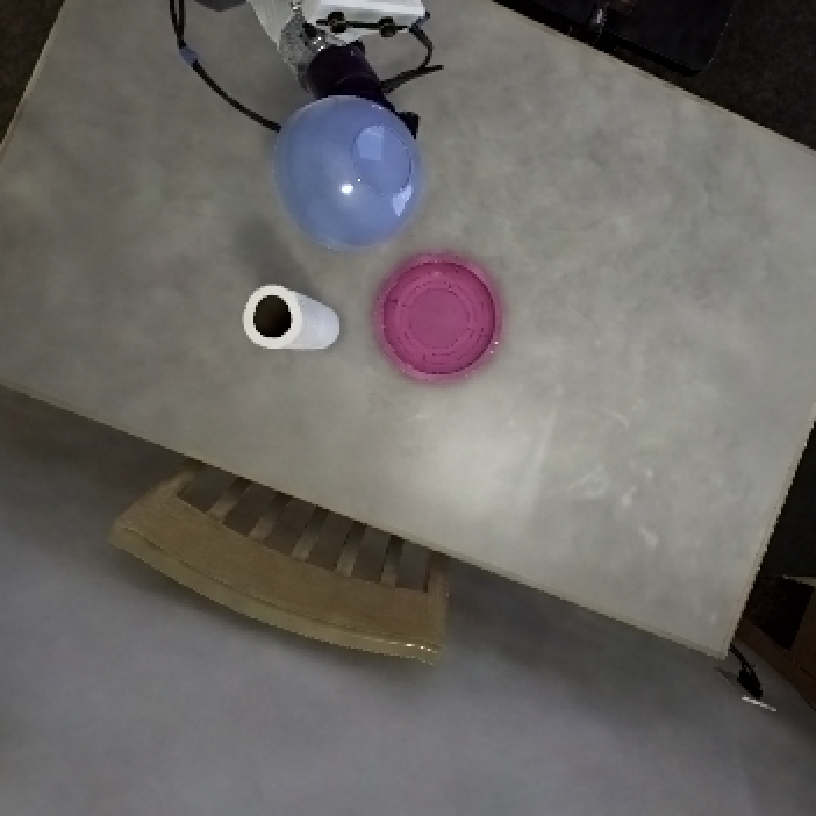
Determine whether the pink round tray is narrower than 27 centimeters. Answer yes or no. yes
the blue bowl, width 13.9 centimeters
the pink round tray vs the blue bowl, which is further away the pink round tray
